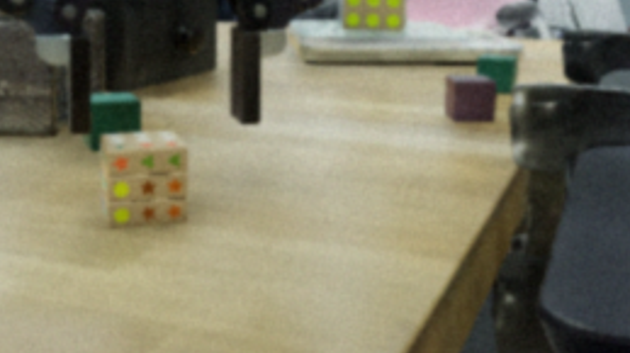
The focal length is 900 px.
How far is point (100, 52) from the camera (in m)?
0.567
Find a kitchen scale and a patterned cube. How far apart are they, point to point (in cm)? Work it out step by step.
Kitchen scale: at (334, 40), depth ≈ 77.3 cm
Patterned cube: at (383, 3), depth ≈ 82.1 cm
Difference across the image ≈ 5.7 cm
Depth difference = 82.1 − 77.3 = 4.8 cm
Distance = √(difference across the image² + depth difference²) = √(5.7² + 4.8²) = 7.5 cm
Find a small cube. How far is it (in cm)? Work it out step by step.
Location: (139, 183)
Opposite edges: (142, 131), (146, 226)
Size in pixels = √((146 − 142)² + (226 − 131)²) = 95 px
Real size ≈ 3.7 cm
Depth = focal length × real size ÷ size in pixels = 900 × 3.7 ÷ 95 = 35.1 cm
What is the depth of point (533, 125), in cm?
41.4
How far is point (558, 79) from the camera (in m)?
0.725
